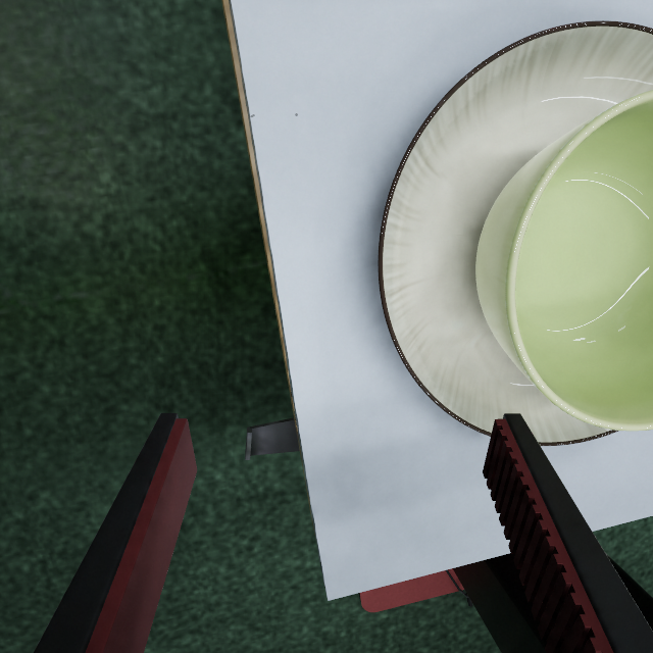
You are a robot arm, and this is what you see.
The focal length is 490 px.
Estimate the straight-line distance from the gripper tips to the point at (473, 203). 126 millimetres.
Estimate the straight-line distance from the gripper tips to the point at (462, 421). 92 millimetres.
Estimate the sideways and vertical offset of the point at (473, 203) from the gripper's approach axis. Right 63 millimetres, up 36 millimetres.
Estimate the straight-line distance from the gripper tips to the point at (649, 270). 175 millimetres.
